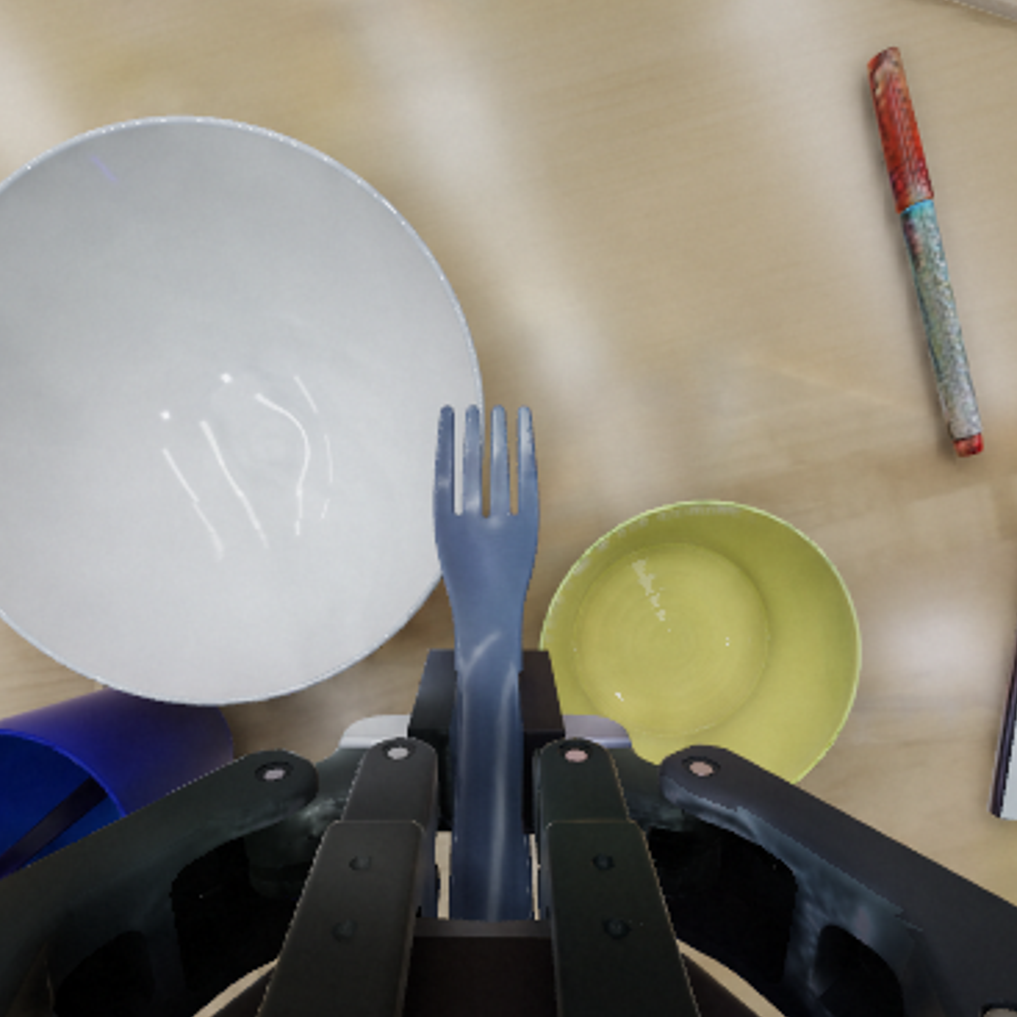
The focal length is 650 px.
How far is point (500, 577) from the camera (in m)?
0.15
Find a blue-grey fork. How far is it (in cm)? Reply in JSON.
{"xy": [491, 838], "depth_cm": 12.2}
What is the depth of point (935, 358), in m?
0.26
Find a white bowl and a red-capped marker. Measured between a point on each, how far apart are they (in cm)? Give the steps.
White bowl: pixel (195, 522), depth: about 25.9 cm
Red-capped marker: pixel (957, 383), depth: about 26.1 cm
Difference across the image: about 30.9 cm
Depth difference = 26.1 - 25.9 = 0.2 cm
Total distance = sqrt(difference across the image^2 + depth difference^2) = sqrt(30.9^2 + 0.2^2) = 30.9 cm
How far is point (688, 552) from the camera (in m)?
0.27
